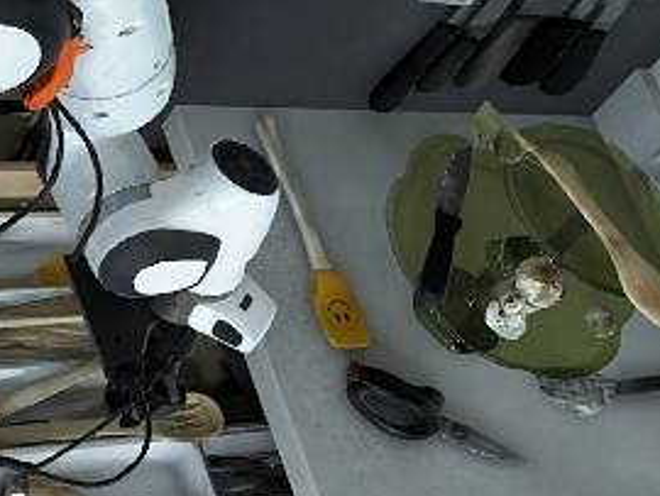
measured depth of the surface at (321, 377) ... 1.82m
depth diff the surface at (460, 372) - the surface at (62, 8) ... 0.74m
nearer the camera, the surface at (84, 199) or the surface at (529, 89) ... the surface at (84, 199)
camera depth of the surface at (182, 157) ... 1.94m
